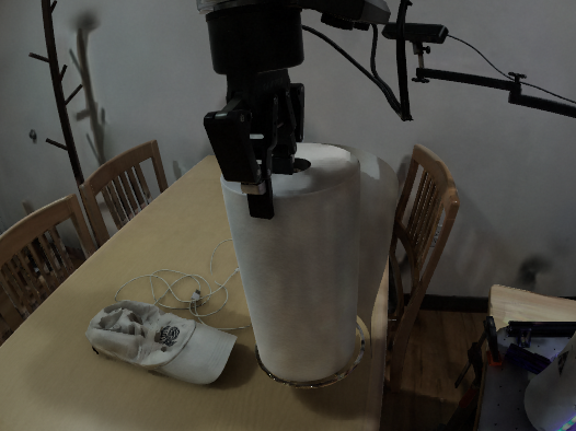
Estimate how far the white cap at [162, 338] lies from the white charging cable at [194, 298] in the physical scene. Measure in mm. Reply in plain English.
Around 141 millimeters, point to point.
Calculate the distance from the white paper towel roll at [306, 281] to the chair at [98, 179]. Measure in mm. Reply in plain English.
It comes to 1037 millimeters.
how far away is the chair at [98, 179] from the camera in this shot
Measure in mm. Reply in plain English.
Depth: 1089 millimeters.
So how far away from us is the white cap at [162, 338] in this picture? Measure in mm. Reply in plain English.
The white cap at [162, 338] sits about 545 millimeters away.
Please tell me whether the white paper towel roll at [306, 281] or the white charging cable at [194, 298] is farther from the camera. Reply in plain English.
The white charging cable is further.
the camera and the spot at pixel [575, 271] less than 610 millimeters apart?
no
Along the viewing direction, how far away is the spot at pixel [114, 377]? Measure in mm. Reply in plain English.
Depth: 508 millimeters.
